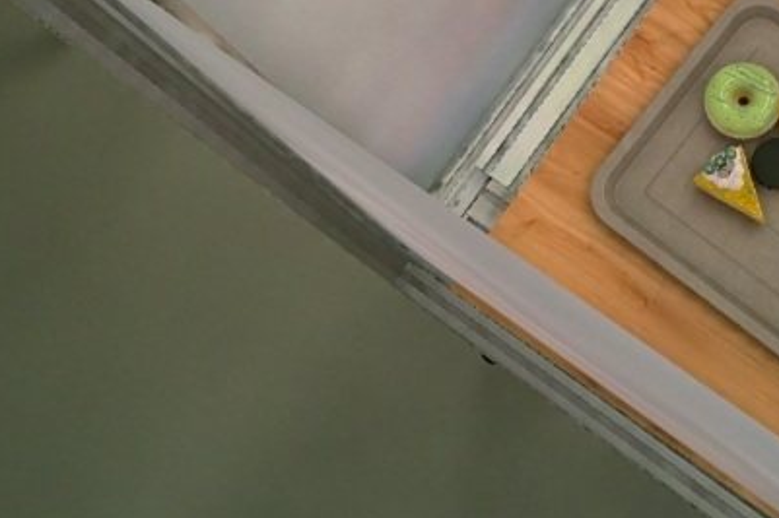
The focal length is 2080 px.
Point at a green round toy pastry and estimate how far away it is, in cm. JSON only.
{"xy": [760, 117], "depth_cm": 184.8}
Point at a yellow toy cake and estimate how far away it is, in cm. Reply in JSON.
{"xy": [729, 163], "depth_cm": 183.3}
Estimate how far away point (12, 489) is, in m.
2.673
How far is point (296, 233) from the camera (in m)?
2.712
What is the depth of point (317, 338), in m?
2.670
